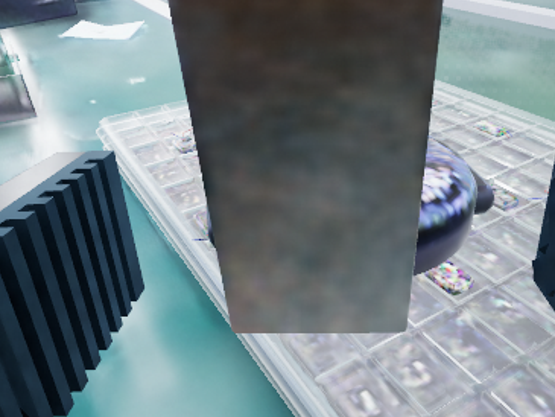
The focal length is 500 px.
Say how far the white paper at (120,34) is from the surface at (379,120).
A: 113 cm
B: 224 cm
C: 159 cm
D: 80 cm
Answer: D
Which is farther out, the white paper at (120,34) or the surface at (415,78)?
A: the surface at (415,78)
B: the white paper at (120,34)
Answer: B
So how far away from us is the surface at (263,311) in this picture?
A: 2 cm
B: 3 cm
C: 6 cm
D: 4 cm
Answer: C
What's the distance to the surface at (379,120) from the camera position?
A: 7 cm
B: 3 cm
C: 5 cm
Answer: C
So how far away from us is the surface at (409,271) in this picture?
A: 4 cm
B: 6 cm
C: 9 cm
Answer: B
